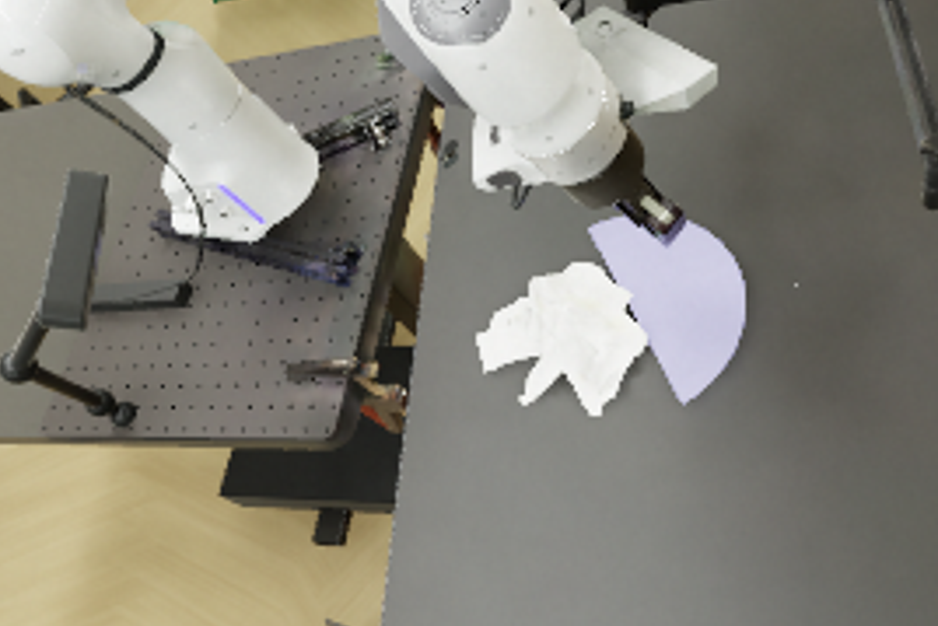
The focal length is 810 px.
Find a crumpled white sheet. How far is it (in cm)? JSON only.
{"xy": [579, 326], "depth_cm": 85.3}
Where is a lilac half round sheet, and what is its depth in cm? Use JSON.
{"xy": [705, 274], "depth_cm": 87.6}
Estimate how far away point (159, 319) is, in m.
1.110
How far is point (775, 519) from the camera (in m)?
0.747
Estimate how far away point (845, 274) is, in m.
0.827
